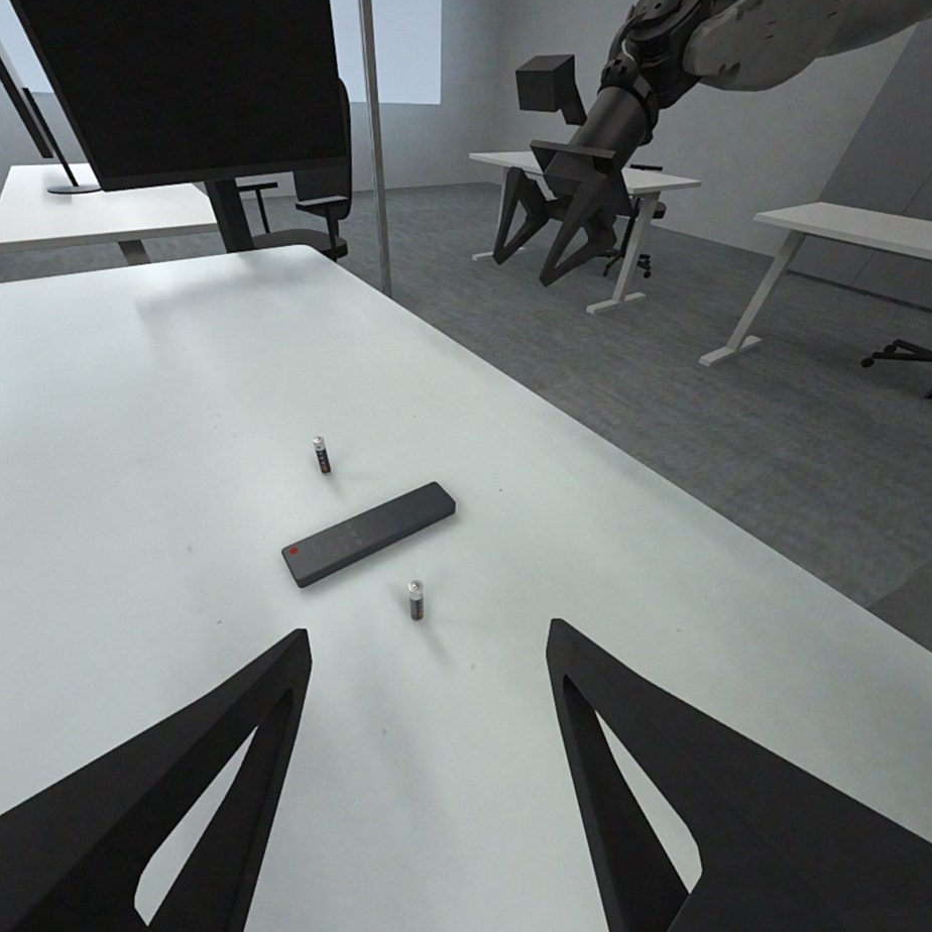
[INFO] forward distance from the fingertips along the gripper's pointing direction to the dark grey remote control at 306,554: 7.4 inches.
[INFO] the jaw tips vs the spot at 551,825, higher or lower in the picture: Higher.
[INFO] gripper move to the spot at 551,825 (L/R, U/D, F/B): Right 2.5 inches, then down 6.7 inches, then forward 1.3 inches.
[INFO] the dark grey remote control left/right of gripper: Left.
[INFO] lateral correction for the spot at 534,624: Right.
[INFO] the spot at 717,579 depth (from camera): 13.0 inches.
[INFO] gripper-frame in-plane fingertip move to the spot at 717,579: Right 9.3 inches, then down 4.5 inches.
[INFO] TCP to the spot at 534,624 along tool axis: 5.6 inches.
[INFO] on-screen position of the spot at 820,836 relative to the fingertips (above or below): Below.
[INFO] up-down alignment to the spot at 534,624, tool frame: Down 5.0 inches.
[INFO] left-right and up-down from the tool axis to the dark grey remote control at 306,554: Left 4.1 inches, then down 3.5 inches.
